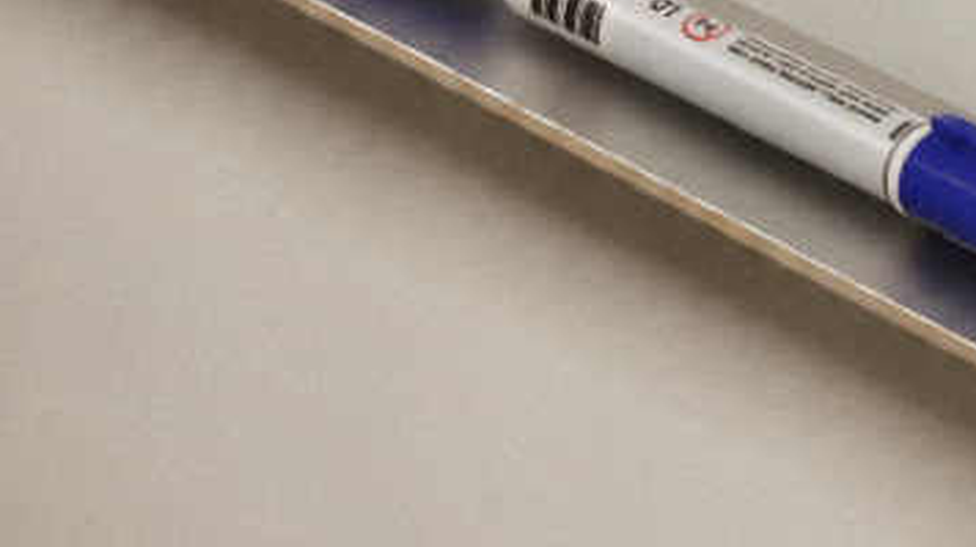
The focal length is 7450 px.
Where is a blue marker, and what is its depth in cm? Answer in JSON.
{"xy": [831, 111], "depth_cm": 119.4}
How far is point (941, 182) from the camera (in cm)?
117.4
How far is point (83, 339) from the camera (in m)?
1.474
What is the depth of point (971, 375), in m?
1.279
